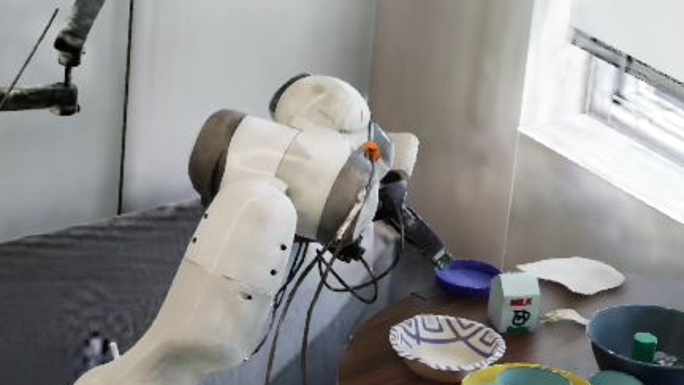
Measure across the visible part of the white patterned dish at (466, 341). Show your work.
True size ≈ 14.1 cm
Edge pixels: (395, 348), (505, 348)
Size in pixels = 505 − 395 = 110 px
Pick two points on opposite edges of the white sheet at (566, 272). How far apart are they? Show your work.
True size ≈ 13.7 cm
Edge pixels: (526, 264), (621, 283)
Size in pixels = √((621 − 526)² + (283 − 264)²) = 97 px
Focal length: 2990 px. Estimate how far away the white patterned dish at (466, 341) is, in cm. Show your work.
Distance = focal length × true size ÷ size in pixels = 2990 × 14.1 ÷ 110 = 383.3 cm
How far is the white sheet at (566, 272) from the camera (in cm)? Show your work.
Distance = focal length × true size ÷ size in pixels = 2990 × 13.7 ÷ 97 = 422.3 cm
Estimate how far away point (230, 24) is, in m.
5.117
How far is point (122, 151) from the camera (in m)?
5.069
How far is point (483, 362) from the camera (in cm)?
374.0
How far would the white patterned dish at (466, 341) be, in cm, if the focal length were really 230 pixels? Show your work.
Distance = focal length × true size ÷ size in pixels = 230 × 14.1 ÷ 110 = 29.5 cm
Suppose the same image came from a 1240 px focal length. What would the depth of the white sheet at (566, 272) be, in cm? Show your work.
Distance = focal length × true size ÷ size in pixels = 1240 × 13.7 ÷ 97 = 175.1 cm
